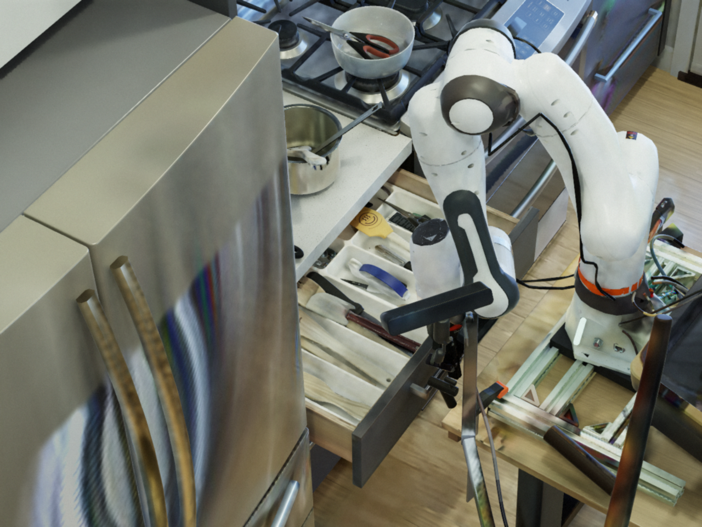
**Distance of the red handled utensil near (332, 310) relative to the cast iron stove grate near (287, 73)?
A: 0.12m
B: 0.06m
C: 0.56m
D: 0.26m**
C

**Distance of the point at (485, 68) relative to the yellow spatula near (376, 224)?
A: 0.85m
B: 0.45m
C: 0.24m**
A

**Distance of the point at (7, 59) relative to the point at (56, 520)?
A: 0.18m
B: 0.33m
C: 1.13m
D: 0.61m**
D

